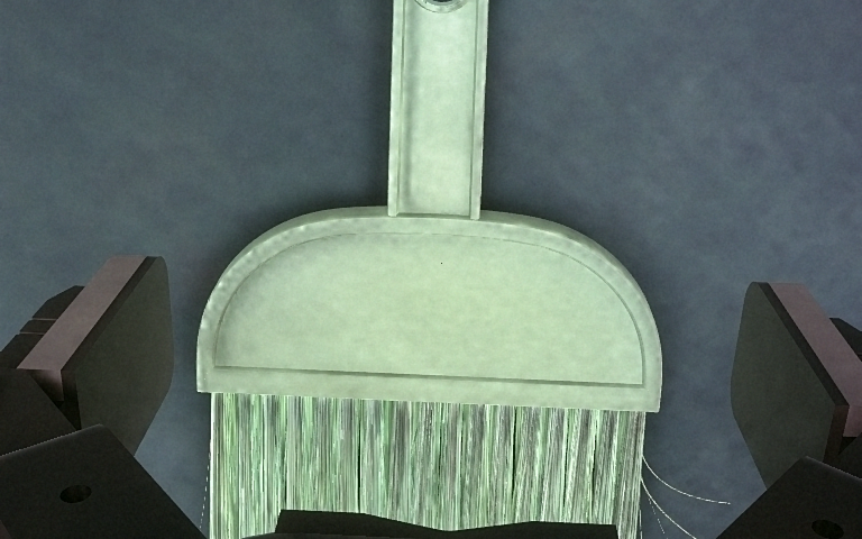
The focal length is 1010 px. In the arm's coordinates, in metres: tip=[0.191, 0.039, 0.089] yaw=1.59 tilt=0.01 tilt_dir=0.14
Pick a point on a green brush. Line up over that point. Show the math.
Green brush: at (336, 295)
Where the gripper would land: (457, 149)
Offset right in the picture ≈ -0.028 m
Offset up in the picture ≈ -0.038 m
Picture right, in the arm's axes = (cos(yaw), sin(yaw)) = (cos(1.59), sin(1.59)) = (-0.019, 1.000)
Picture up, in the arm's axes = (-sin(yaw), cos(yaw)) = (-1.000, -0.019)
Move = offset right · picture right + offset up · picture up = -0.028 · (-0.019, 1.000) + (-0.038) · (-1.000, -0.019) = (0.039, -0.027) m
New position = tip + move = (0.191, 0.039) + (0.039, -0.027) = (0.230, 0.012) m
Length of the move = √(0.039² + (-0.027)²) = 0.047 m
Lined up before moving (within 0.02 m)? 0.047 ≥ 0.02, so no
